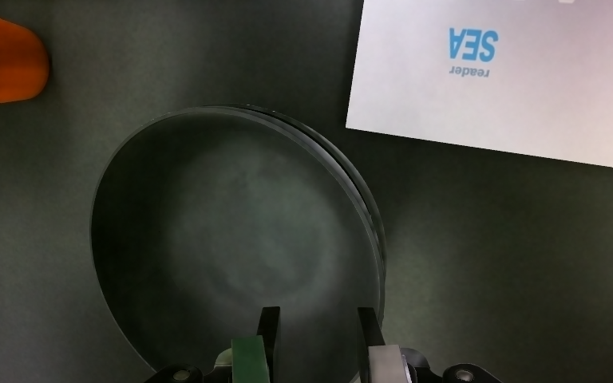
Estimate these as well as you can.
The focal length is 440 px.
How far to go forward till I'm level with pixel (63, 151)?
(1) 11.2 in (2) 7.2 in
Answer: (2)
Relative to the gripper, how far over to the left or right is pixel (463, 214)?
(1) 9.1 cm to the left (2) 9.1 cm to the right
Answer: (2)
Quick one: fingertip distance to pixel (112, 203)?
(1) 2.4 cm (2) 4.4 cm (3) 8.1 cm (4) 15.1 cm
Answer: (4)
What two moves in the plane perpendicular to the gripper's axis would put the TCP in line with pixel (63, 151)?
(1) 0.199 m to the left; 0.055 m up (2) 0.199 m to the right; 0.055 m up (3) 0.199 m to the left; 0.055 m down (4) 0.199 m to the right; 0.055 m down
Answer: (1)
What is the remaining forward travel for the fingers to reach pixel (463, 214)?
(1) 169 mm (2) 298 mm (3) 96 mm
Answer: (3)
